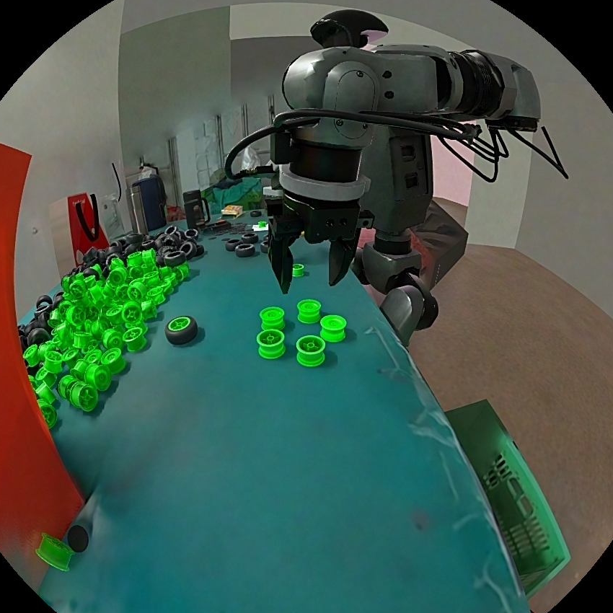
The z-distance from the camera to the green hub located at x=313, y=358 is 29 centimetres.
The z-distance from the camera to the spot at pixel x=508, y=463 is 44 centimetres.
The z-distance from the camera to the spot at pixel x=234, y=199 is 203 centimetres.
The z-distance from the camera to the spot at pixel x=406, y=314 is 49 centimetres.
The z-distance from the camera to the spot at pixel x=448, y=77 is 12 centimetres.
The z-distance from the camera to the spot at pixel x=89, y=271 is 45 centimetres.
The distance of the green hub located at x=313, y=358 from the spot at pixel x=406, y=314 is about 28 centimetres.
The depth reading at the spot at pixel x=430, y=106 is 13 centimetres.
